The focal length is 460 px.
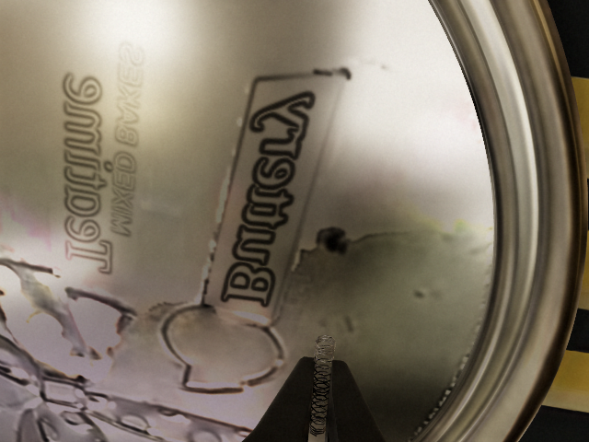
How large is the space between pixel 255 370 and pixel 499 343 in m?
0.066

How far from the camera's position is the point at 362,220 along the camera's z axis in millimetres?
108

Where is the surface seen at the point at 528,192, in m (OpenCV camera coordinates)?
(0.049, -0.006, 0.097)

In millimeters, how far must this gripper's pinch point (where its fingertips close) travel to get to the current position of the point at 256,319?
26

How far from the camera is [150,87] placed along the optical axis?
9.9 centimetres

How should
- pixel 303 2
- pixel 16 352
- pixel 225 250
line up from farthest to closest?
pixel 16 352, pixel 225 250, pixel 303 2

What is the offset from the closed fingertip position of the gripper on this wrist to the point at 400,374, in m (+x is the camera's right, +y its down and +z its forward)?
(0.023, 0.006, 0.021)

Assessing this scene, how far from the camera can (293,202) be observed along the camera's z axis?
4.25 inches

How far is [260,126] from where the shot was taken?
10.0cm

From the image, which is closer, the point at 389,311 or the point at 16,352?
the point at 389,311

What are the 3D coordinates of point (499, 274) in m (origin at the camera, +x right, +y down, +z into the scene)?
(0.049, 0.013, 0.110)

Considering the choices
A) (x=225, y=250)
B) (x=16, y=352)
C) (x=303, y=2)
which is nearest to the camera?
(x=303, y=2)

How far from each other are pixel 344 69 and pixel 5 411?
155 mm

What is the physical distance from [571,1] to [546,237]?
4.6cm

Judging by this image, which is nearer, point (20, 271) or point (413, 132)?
point (413, 132)

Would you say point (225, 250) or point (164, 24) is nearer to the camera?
point (164, 24)

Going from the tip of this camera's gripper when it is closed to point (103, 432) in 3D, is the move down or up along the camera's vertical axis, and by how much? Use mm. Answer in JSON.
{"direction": "down", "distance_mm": 34}

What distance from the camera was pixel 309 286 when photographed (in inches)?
4.66

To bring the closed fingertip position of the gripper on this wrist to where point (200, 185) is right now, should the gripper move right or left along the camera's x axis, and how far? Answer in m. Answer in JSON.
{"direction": "left", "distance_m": 0.028}

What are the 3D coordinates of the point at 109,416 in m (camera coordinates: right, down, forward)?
(-0.060, 0.064, 0.150)

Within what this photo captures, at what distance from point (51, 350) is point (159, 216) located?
0.062 meters

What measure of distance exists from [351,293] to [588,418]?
8.0cm

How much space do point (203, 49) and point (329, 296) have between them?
6.6 cm

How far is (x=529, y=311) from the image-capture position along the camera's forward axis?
0.360 feet

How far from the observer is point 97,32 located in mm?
95

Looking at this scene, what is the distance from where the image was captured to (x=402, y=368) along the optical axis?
127 millimetres

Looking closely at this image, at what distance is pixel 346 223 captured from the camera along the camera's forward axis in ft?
0.357
